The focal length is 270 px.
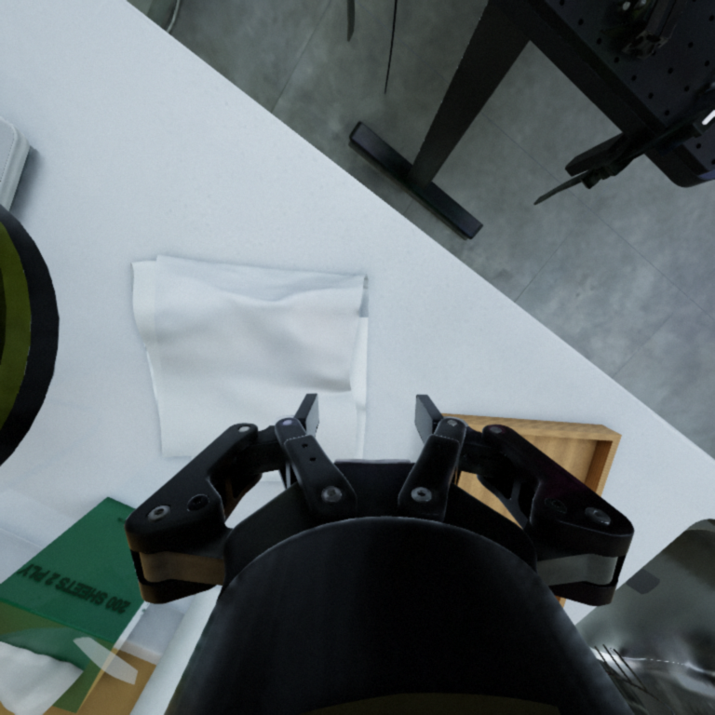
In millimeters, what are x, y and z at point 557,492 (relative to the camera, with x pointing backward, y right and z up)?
(-84, 62, -42)

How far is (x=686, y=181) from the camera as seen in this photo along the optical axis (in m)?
0.364

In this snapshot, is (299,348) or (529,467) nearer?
(529,467)

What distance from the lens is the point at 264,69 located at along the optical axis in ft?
3.096

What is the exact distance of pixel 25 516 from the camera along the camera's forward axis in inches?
13.86

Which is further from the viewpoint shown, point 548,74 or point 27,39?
point 548,74

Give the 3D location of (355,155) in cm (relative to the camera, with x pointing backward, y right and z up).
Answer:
(-100.7, -0.9, 75.6)

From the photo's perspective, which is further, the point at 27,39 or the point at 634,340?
the point at 634,340

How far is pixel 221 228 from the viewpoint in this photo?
0.275 meters

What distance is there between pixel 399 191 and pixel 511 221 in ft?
1.502

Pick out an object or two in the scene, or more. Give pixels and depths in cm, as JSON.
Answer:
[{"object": "wooden tray wall", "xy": [604, 454], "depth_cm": 31.6}]

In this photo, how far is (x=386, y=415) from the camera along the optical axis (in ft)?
1.064

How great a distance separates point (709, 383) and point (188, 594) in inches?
79.51

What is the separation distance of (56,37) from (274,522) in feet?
1.441

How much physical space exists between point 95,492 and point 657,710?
49.49 inches

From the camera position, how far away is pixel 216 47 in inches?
36.55

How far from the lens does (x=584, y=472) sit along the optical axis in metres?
0.336

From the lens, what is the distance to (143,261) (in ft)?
0.891
